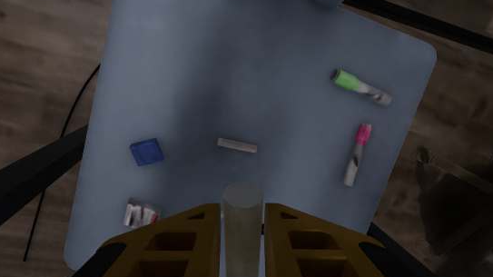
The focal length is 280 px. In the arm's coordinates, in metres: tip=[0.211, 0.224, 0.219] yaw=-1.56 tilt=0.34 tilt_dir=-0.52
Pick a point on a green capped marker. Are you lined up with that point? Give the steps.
Green capped marker: at (385, 98)
Going straight down, the gripper lands at: (204, 106)
Offset right in the image ≈ 0.257 m
Offset up in the image ≈ 0.012 m
Image right, in the arm's axes = (cos(yaw), sin(yaw)) = (cos(-1.56), sin(-1.56)) = (0.011, -1.000)
Image up, in the arm's axes = (-sin(yaw), cos(yaw)) = (1.000, 0.011)
Move = offset right * image right + offset up * image up = 0.257 * (0.011, -1.000) + 0.012 * (1.000, 0.011) = (0.015, -0.257) m
Target = tip + move = (0.211, 0.224) + (0.015, -0.257) = (0.226, -0.033) m
Length of the move = sqrt(0.015^2 + (-0.257)^2) = 0.257 m
Lined up (within 0.02 m)? 0.257 >= 0.02, so no
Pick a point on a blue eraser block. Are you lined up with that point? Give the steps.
Blue eraser block: at (152, 153)
Going straight down, the gripper lands at: (204, 106)
Offset right in the image ≈ -0.068 m
Offset up in the image ≈ -0.055 m
Image right, in the arm's axes = (cos(yaw), sin(yaw)) = (cos(-1.56), sin(-1.56)) = (0.011, -1.000)
Image up, in the arm's axes = (-sin(yaw), cos(yaw)) = (1.000, 0.011)
Move = offset right * image right + offset up * image up = -0.068 * (0.011, -1.000) + (-0.055) * (1.000, 0.011) = (-0.056, 0.067) m
Target = tip + move = (0.211, 0.224) + (-0.056, 0.067) = (0.155, 0.291) m
Length of the move = sqrt((-0.056)^2 + 0.067^2) = 0.087 m
Lined up (within 0.02 m)? 0.087 >= 0.02, so no
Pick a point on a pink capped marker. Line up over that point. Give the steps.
Pink capped marker: at (350, 173)
Going straight down, the gripper lands at: (204, 106)
Offset right in the image ≈ 0.216 m
Offset up in the image ≈ -0.101 m
Image right, in the arm's axes = (cos(yaw), sin(yaw)) = (cos(-1.56), sin(-1.56)) = (0.011, -1.000)
Image up, in the arm's axes = (-sin(yaw), cos(yaw)) = (1.000, 0.011)
Move = offset right * image right + offset up * image up = 0.216 * (0.011, -1.000) + (-0.101) * (1.000, 0.011) = (-0.099, -0.217) m
Target = tip + move = (0.211, 0.224) + (-0.099, -0.217) = (0.112, 0.007) m
Length of the move = sqrt((-0.099)^2 + (-0.217)^2) = 0.239 m
Lined up before moving (within 0.02 m)? 0.239 >= 0.02, so no
